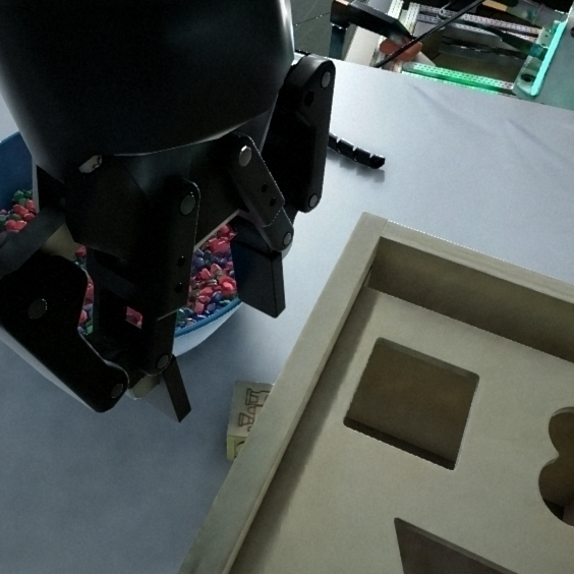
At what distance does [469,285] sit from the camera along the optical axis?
0.696ft

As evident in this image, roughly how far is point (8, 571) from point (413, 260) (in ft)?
0.727

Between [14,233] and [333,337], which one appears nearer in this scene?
[14,233]

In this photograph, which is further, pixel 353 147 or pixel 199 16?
pixel 353 147

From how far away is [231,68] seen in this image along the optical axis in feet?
0.433

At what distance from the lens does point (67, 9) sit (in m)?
0.115

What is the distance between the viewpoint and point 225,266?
1.085 feet

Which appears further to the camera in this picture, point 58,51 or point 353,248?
point 353,248

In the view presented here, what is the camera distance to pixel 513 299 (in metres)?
0.209

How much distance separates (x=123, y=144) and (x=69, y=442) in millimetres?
216

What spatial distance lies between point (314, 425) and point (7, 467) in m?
0.192

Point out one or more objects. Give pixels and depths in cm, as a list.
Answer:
- small black strip (342,150): 44.9 cm

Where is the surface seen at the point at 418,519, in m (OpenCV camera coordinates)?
(0.036, 0.063, 0.165)

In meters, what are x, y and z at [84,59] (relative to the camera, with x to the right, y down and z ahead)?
(-0.040, -0.045, 0.122)

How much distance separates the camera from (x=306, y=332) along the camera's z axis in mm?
186

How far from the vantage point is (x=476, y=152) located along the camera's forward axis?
18.52 inches

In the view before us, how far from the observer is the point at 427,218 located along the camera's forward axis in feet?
1.385

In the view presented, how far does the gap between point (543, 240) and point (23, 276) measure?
1.188 feet
